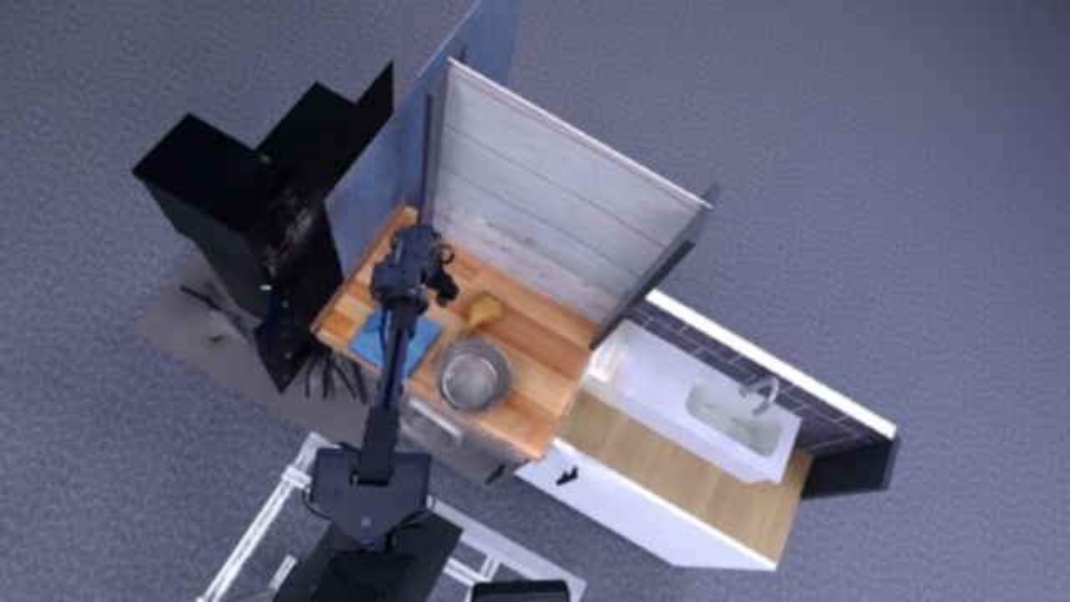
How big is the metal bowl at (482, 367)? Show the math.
True span: about 11.9 cm
Opposite edges: (433, 376), (511, 376)
Span in pixels = 511 - 433 = 78 px
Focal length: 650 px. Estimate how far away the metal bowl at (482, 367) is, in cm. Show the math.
Depth = focal length * true span / span in pixels = 650 * 11.9 / 78 = 99.2 cm
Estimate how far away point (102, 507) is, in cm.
138.9
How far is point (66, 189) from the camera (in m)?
1.615
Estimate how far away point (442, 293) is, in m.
0.821
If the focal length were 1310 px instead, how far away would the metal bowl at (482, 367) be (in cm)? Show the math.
Depth = focal length * true span / span in pixels = 1310 * 11.9 / 78 = 199.9 cm
